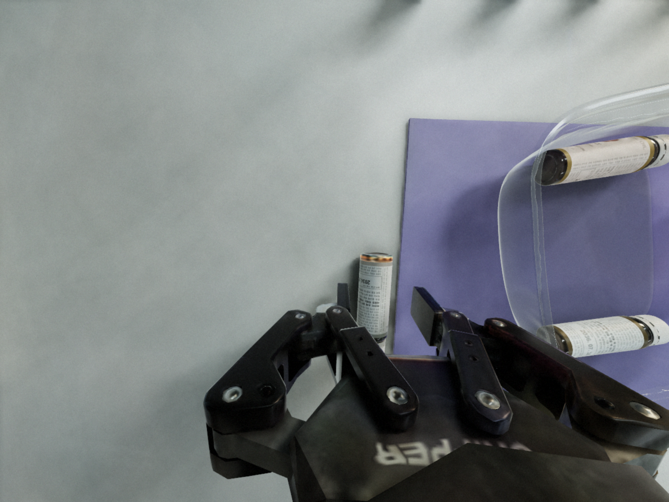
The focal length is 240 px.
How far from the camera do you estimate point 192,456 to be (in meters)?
0.208

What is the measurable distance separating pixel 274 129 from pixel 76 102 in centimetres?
14.9

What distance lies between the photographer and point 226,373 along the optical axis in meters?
0.078

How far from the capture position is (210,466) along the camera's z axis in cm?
20.9

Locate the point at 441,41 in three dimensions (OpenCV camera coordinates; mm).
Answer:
(77, -151, 170)

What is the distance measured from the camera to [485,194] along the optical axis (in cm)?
18.0

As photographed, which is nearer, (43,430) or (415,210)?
(415,210)

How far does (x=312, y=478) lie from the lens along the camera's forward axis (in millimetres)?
53

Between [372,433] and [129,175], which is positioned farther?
[129,175]

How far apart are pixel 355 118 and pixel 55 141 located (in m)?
0.227

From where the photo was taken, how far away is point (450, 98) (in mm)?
175

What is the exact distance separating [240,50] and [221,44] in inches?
0.57

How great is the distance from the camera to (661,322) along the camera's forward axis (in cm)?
16.9

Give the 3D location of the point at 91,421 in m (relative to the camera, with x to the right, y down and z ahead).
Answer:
(-0.210, 0.147, 0.205)

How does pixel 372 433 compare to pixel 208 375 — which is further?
pixel 208 375

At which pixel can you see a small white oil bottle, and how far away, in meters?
[367,310], 0.169 meters

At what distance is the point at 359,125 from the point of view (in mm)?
177

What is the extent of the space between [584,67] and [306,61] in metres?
0.202
